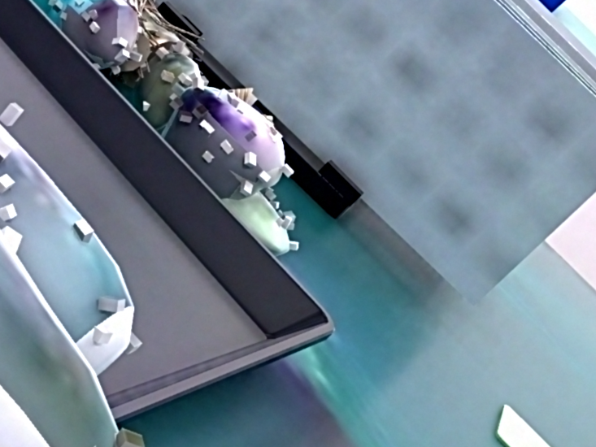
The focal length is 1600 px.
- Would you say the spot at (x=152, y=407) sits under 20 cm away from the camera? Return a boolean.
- False
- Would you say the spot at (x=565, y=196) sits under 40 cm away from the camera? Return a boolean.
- False
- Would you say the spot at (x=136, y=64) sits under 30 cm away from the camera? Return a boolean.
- False
